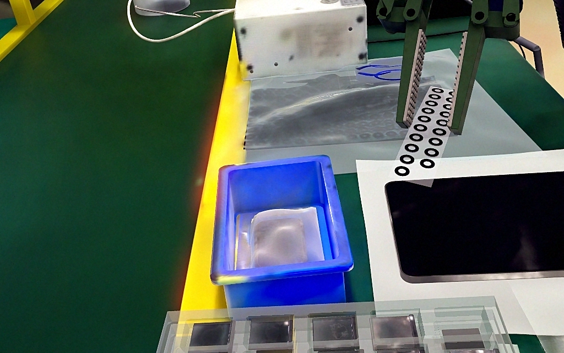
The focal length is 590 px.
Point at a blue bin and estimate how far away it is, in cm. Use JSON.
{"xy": [253, 198], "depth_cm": 53.9}
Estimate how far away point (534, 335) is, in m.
0.399
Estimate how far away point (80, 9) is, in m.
1.228
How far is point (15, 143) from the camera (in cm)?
73.4
